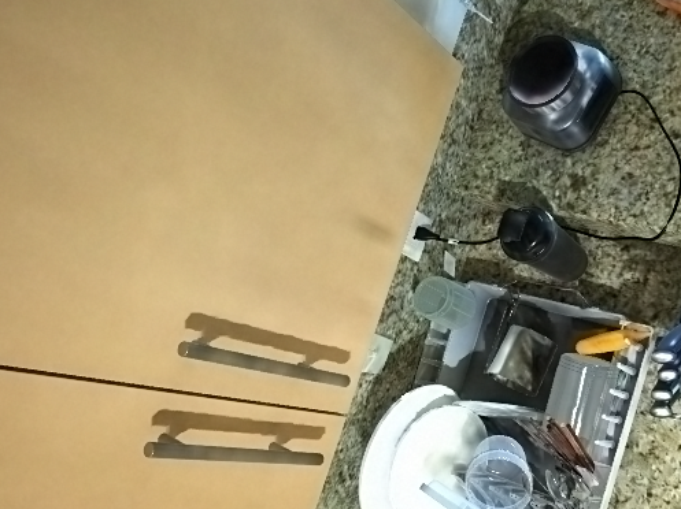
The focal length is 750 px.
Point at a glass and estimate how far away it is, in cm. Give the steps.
Position in the image: (439, 300)
Endpoints: (416, 288), (474, 317)
Span in pixels = sqrt((474 - 416)**2 + (317 - 288)**2) = 65 px
Physical span ~ 11.3 cm
Depth = focal length * physical span / span in pixels = 750 * 11.3 / 65 = 130.4 cm
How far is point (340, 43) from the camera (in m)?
0.651
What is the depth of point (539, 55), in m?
1.174
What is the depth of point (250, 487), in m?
0.704
